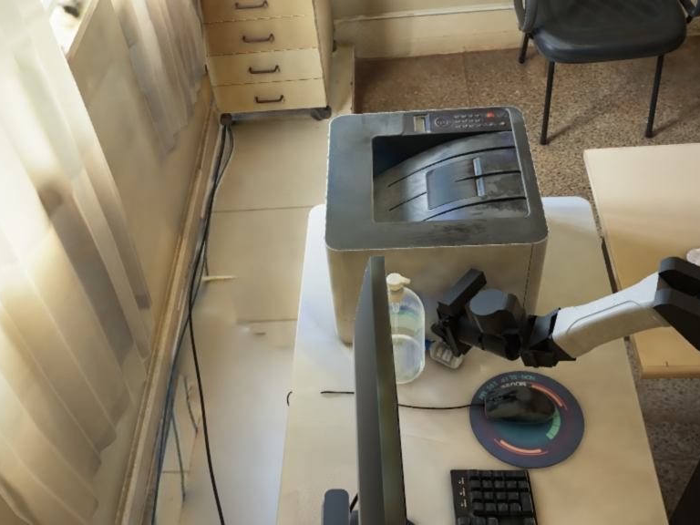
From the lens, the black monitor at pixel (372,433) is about 0.87 metres away.
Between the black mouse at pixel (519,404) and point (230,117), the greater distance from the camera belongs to point (230,117).
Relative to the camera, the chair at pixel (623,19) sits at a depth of 2.69 metres.
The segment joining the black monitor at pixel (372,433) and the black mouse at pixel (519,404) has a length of 0.56 metres.
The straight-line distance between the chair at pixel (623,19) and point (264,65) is 1.25 metres.
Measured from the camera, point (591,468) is 1.31 metres away.
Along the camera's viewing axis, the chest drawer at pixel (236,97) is 2.97 metres out.
